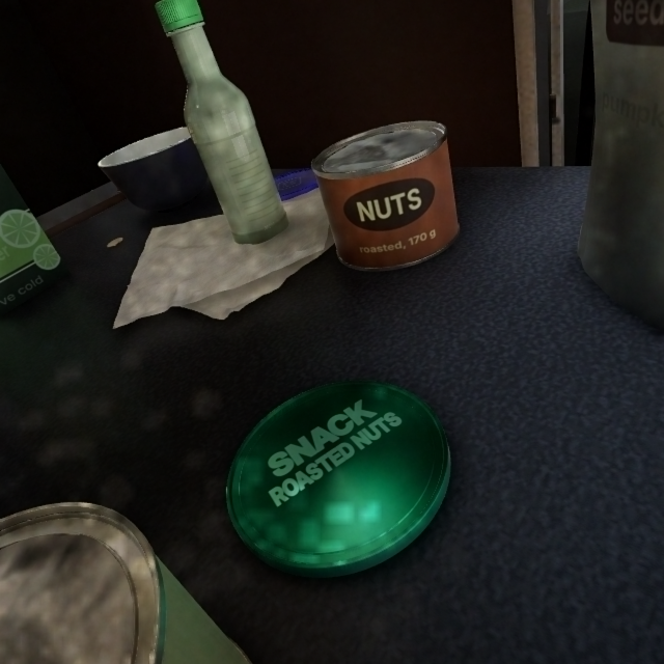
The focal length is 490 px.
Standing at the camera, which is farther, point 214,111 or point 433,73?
point 433,73

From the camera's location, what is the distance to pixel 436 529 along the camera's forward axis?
15.9cm

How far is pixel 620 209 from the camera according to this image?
8.15 inches

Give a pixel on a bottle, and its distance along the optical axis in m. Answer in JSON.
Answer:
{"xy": [223, 116], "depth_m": 0.326}

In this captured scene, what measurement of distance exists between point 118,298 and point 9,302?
0.388 ft

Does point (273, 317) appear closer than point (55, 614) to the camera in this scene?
No

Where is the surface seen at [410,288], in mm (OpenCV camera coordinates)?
(45, -25, 281)

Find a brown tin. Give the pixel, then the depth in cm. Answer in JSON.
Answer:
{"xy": [389, 174], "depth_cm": 26.8}

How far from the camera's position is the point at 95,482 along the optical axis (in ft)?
0.723

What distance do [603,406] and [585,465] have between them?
29 mm

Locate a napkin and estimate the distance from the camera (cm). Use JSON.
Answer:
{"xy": [167, 268], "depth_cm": 38.1}

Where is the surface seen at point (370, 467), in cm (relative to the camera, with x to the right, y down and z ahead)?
(1.4, 5.0, 17.8)

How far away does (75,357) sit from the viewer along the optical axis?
12.74 inches

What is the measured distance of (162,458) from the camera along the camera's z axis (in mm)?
222

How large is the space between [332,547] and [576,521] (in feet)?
0.249

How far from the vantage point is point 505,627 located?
0.131m

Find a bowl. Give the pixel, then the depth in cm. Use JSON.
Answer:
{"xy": [169, 185], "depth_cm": 50.0}

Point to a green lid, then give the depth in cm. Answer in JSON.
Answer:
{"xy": [287, 503], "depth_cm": 17.5}

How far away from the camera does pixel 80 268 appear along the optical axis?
0.469 meters

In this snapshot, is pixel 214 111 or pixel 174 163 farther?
pixel 174 163

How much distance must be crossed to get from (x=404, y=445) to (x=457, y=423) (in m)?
0.025

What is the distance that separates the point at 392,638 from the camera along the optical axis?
137 millimetres
